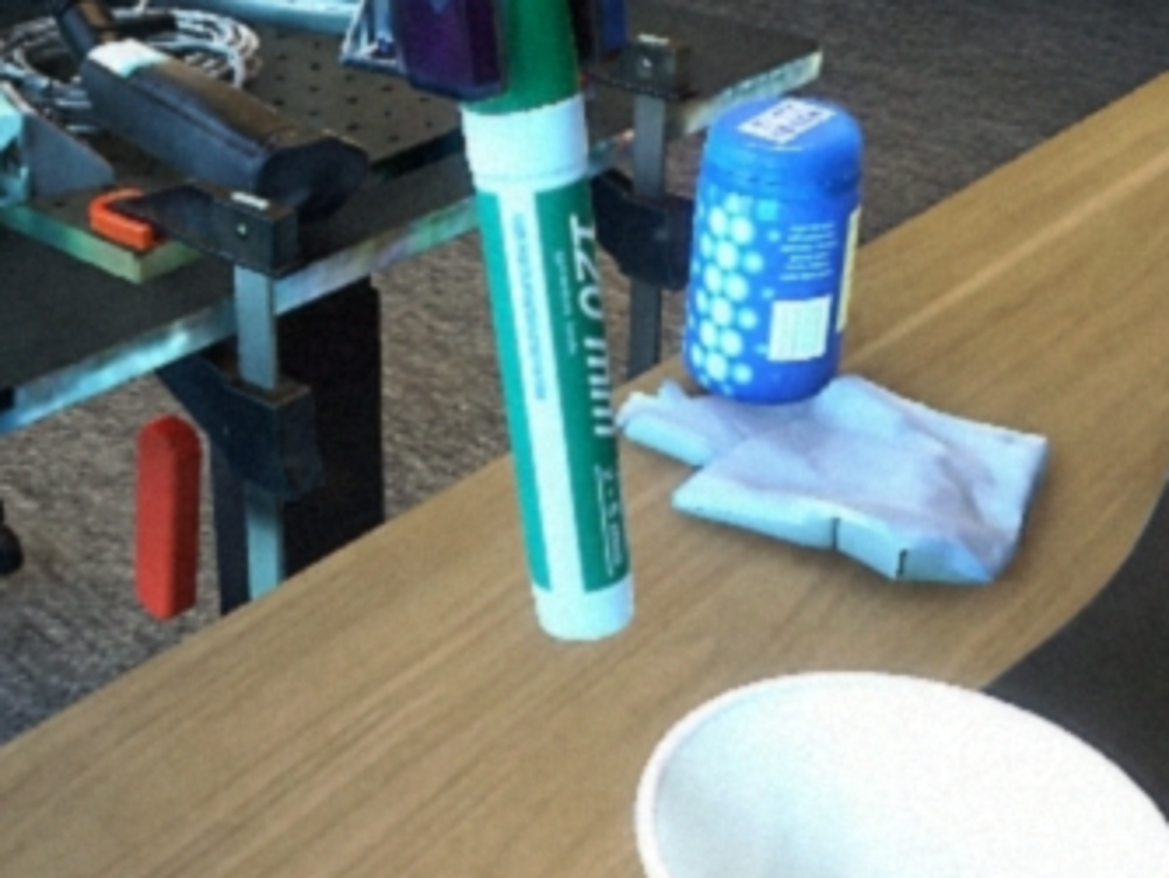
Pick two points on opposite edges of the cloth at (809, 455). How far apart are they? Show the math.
Actual span ~ 14.2 cm
Opposite edges: (630, 398), (1025, 525)
Apparent span = sqrt((1025 - 630)**2 + (525 - 398)**2) = 415 px
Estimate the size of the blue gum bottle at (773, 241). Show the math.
Actual span ~ 10.8 cm
Opposite edges: (759, 405), (787, 97)
Apparent span = sqrt((787 - 759)**2 + (405 - 97)**2) = 309 px
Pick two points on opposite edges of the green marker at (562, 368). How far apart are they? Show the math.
Actual span ~ 1.8 cm
Opposite edges: (500, 376), (608, 363)
Apparent span = sqrt((608 - 500)**2 + (376 - 363)**2) = 109 px
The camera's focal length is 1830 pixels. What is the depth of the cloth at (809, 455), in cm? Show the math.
Depth = focal length * actual span / apparent span = 1830 * 14.2 / 415 = 62.6 cm
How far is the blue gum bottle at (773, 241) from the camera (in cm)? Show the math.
Depth = focal length * actual span / apparent span = 1830 * 10.8 / 309 = 64.0 cm
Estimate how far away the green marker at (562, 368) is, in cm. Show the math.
Depth = focal length * actual span / apparent span = 1830 * 1.8 / 109 = 30.2 cm
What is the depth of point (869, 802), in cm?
34.7
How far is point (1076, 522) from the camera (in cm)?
58.7
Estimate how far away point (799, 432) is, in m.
0.63
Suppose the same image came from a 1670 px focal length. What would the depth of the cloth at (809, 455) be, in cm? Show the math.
Depth = focal length * actual span / apparent span = 1670 * 14.2 / 415 = 57.1 cm
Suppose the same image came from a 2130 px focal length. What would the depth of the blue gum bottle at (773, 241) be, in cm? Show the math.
Depth = focal length * actual span / apparent span = 2130 * 10.8 / 309 = 74.4 cm
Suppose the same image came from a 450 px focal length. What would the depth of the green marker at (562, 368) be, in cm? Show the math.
Depth = focal length * actual span / apparent span = 450 * 1.8 / 109 = 7.4 cm
